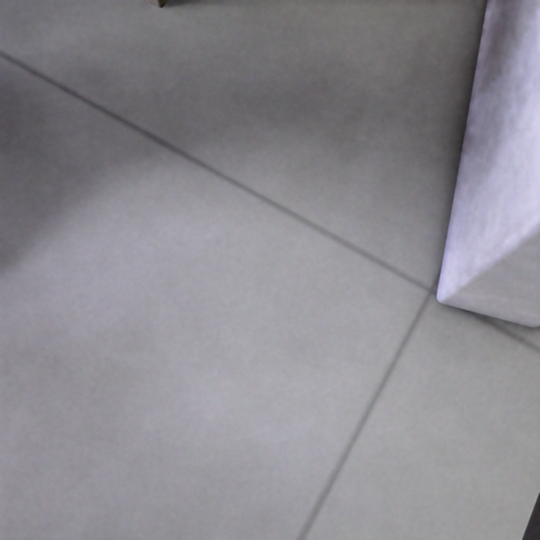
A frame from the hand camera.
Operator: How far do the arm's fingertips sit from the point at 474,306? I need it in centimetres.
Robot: 36.4 centimetres
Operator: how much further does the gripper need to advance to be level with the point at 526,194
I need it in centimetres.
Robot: 20.4 centimetres
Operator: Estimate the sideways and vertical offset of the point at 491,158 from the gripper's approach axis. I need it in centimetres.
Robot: Right: 15.1 centimetres, then down: 5.7 centimetres
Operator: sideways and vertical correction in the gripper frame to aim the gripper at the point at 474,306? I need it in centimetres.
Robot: Right: 15.8 centimetres, then down: 16.7 centimetres
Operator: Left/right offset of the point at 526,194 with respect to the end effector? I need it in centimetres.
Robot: Right: 13.7 centimetres
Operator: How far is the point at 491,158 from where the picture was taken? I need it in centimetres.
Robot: 36.5 centimetres
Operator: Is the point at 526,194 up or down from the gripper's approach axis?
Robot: Down
